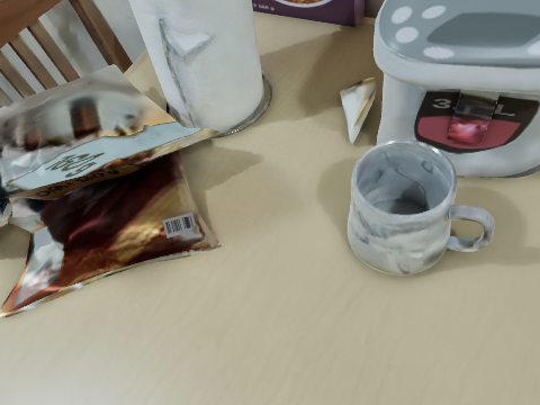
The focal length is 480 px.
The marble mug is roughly 0.116 metres across.
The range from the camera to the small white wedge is 0.598 metres.
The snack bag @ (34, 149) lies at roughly 0.565 metres from the camera.
